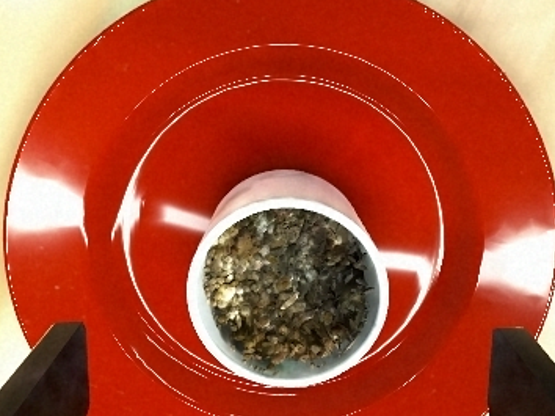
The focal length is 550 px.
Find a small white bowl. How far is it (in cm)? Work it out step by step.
Pixel: (254, 198)
Edges: (229, 191), (336, 374)
Span in pixels = √((336 − 229)² + (374 − 191)²) = 212 px
Physical span ≈ 8.8 cm
Distance from the camera = focal length × physical span ÷ span in pixels = 550 × 8.8 ÷ 212 = 22.8 cm
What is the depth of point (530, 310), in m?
0.261
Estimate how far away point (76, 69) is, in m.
0.242
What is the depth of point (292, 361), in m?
0.237
